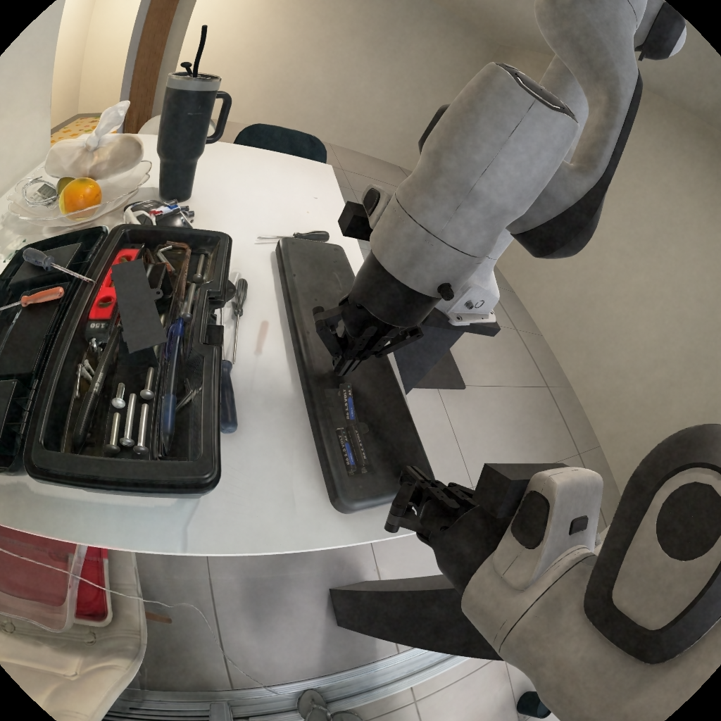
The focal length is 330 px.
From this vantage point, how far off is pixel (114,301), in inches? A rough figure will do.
Close to 10 inches.
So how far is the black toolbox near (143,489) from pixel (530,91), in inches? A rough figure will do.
14 inches
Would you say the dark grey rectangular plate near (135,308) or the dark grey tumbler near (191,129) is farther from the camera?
The dark grey tumbler is the more distant one.
